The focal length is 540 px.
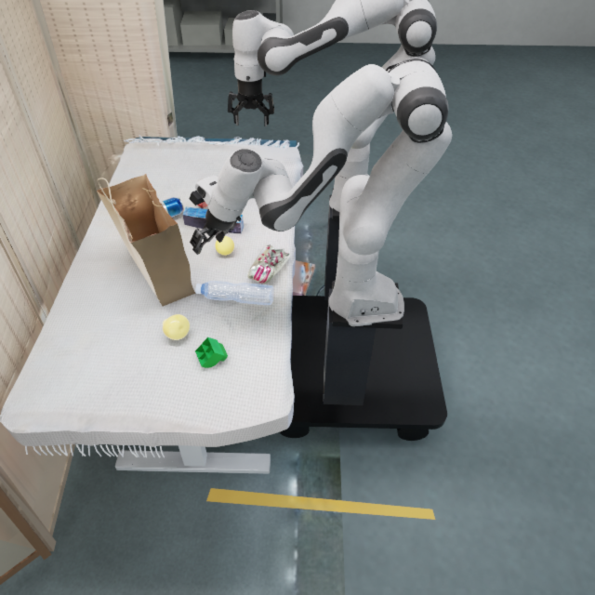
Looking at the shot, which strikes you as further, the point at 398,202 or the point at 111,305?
the point at 111,305

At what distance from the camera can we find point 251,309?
1613 millimetres

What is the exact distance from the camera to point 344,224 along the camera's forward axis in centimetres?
131.7

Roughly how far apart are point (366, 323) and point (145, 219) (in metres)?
0.78

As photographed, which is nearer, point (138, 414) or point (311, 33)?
point (138, 414)

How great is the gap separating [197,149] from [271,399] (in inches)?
50.11

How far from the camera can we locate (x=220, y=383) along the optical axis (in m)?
1.43

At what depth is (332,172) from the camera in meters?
1.19

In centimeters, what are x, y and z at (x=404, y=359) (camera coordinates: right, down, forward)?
(44.0, 25.3, 219.8)

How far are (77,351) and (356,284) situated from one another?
0.80m

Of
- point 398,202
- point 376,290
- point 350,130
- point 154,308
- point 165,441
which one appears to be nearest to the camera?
point 350,130

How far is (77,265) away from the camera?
5.717 ft

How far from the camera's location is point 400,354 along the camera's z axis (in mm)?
2214

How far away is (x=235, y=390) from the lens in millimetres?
1412

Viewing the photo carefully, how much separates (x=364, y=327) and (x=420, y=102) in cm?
71.6

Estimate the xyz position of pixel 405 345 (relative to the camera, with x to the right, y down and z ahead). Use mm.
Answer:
(454, 201, 2248)

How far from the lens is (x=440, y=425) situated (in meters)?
2.00
